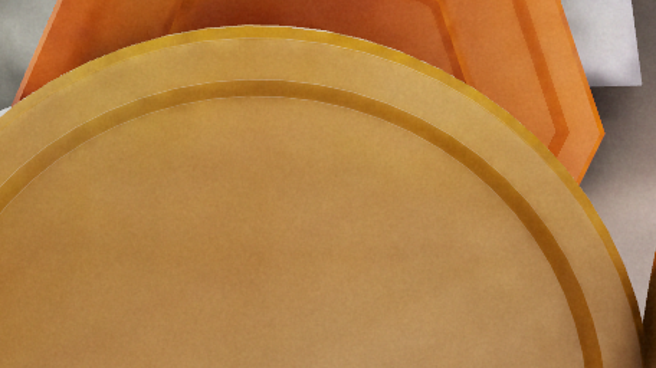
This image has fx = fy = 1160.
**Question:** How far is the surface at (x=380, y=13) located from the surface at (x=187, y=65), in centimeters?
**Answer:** 4.3

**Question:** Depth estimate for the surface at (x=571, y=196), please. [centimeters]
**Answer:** 9.7

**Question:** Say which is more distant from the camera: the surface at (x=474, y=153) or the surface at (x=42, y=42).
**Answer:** surface at (x=42, y=42)

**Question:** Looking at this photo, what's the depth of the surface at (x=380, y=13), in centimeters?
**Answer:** 13.2

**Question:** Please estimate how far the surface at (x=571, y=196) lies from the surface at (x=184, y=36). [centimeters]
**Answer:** 3.5

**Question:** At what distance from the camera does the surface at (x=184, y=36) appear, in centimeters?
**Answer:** 9.5

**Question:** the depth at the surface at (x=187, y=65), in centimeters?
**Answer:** 9.5

